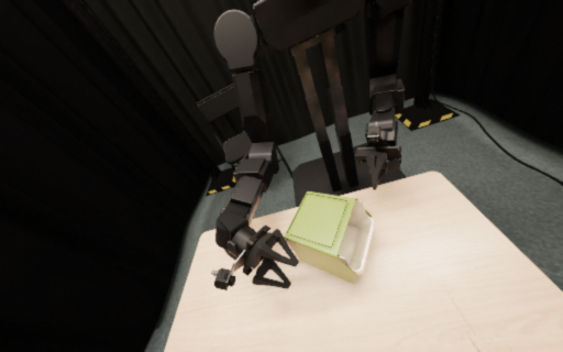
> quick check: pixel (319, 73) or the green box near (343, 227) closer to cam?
The green box near (343, 227).
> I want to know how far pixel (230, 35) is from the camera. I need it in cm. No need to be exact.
49 centimeters.
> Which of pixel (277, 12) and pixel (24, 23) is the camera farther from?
Pixel (24, 23).
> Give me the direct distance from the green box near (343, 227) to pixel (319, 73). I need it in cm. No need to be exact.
169 centimeters.
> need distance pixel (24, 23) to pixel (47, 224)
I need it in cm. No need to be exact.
113 centimeters.
